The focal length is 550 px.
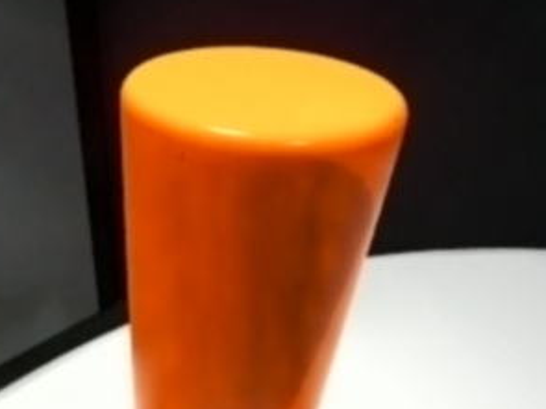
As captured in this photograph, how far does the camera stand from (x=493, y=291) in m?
0.383

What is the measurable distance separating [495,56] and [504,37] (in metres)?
0.028

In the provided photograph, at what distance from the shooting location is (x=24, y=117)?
1479mm

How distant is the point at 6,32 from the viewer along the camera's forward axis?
1.374m

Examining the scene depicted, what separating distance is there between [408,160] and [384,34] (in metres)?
0.229

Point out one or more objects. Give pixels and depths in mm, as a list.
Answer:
- orange rod [250, 193]: 67 mm

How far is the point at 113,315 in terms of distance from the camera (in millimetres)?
1935

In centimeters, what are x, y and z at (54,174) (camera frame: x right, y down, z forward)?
(-66.3, -8.9, 161.1)

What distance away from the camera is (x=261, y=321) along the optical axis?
0.077m

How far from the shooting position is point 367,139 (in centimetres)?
7.0

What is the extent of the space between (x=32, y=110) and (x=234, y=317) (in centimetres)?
158.6

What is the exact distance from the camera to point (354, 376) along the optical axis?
0.975 ft

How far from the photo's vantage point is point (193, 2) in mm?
1343

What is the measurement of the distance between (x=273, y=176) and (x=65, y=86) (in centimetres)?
163.8

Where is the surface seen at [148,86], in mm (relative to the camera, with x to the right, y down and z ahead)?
(-17, -15, 75)
